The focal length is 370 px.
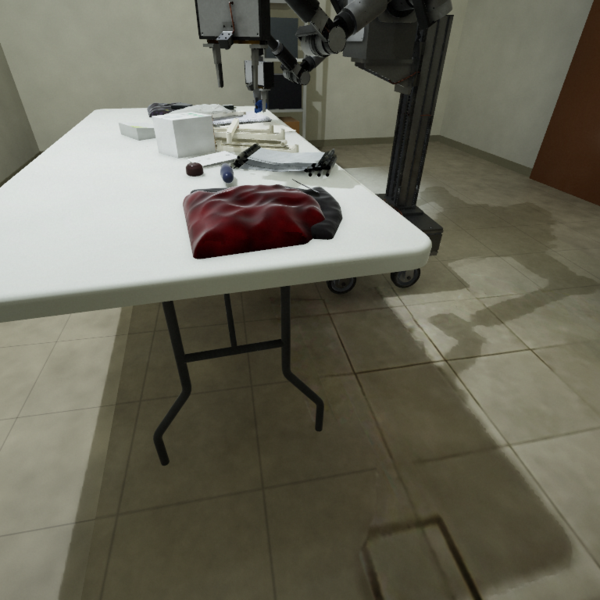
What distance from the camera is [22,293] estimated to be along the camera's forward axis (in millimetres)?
522

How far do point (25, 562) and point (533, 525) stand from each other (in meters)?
1.321

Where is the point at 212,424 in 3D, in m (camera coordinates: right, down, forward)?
(-0.296, 0.423, 1.261)

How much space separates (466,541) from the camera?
3.205ft

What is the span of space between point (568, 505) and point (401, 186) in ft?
4.416

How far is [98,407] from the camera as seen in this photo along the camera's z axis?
4.307 ft

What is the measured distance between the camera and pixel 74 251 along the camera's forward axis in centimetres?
62.7

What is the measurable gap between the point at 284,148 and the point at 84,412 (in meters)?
1.133

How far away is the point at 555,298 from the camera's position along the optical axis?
193.1 cm

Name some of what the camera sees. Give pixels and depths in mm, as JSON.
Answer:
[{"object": "white rectangular slab", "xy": [205, 162], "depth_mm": 1066}, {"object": "white box", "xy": [185, 139], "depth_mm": 1118}, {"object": "dark red bag", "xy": [251, 216], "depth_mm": 681}, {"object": "grey fabric panel", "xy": [276, 155], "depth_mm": 1097}]

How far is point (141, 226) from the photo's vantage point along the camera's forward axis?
0.712 meters

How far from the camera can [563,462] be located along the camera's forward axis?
3.829 feet

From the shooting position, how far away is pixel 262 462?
3.778 ft

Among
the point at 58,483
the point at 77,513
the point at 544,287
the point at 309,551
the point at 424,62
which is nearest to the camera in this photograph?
the point at 309,551

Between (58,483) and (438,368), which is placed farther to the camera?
(438,368)

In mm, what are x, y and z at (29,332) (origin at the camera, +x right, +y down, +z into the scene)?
(-1195, 143, 1641)

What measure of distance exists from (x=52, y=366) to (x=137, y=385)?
0.380 metres

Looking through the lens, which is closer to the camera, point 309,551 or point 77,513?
point 309,551
